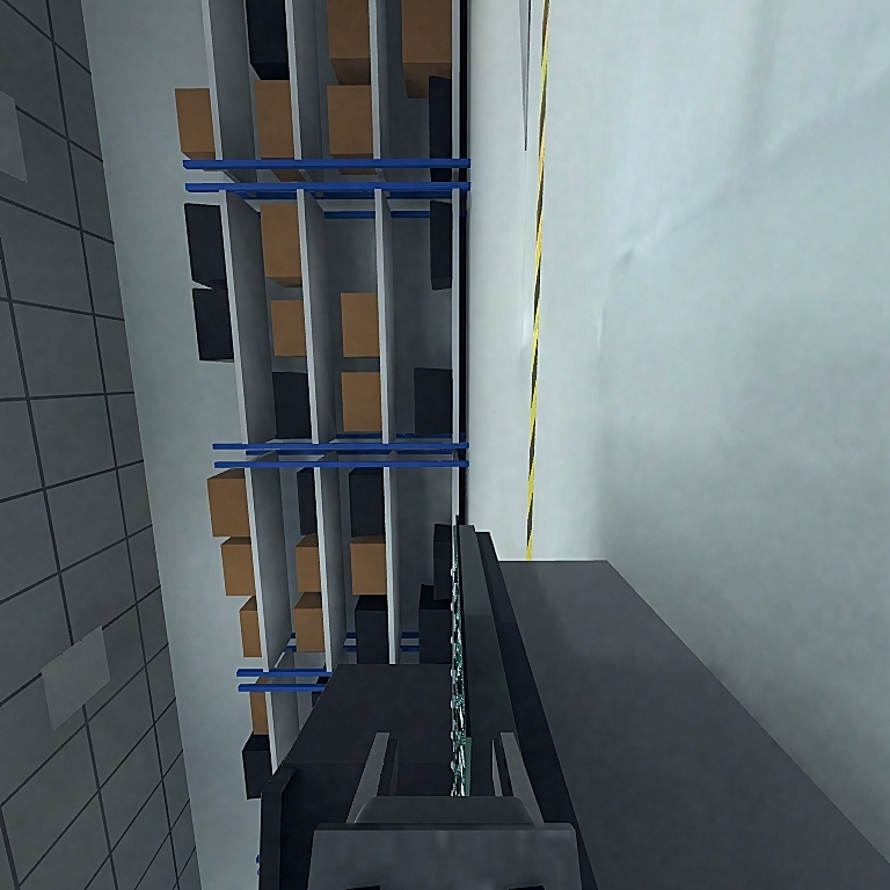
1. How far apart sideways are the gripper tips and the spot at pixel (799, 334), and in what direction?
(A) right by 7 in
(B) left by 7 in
A
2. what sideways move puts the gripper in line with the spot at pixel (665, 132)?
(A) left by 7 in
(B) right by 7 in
B
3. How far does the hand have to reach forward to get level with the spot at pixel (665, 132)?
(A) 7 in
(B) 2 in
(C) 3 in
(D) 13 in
A
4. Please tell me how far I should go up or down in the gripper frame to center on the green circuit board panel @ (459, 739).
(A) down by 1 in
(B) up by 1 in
A
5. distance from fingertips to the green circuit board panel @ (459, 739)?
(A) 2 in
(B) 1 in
A
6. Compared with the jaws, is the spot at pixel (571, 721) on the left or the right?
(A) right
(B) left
A
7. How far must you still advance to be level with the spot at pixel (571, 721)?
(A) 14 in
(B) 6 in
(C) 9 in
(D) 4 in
D
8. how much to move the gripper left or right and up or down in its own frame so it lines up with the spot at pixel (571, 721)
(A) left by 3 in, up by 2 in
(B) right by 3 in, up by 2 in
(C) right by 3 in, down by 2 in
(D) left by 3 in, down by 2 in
C
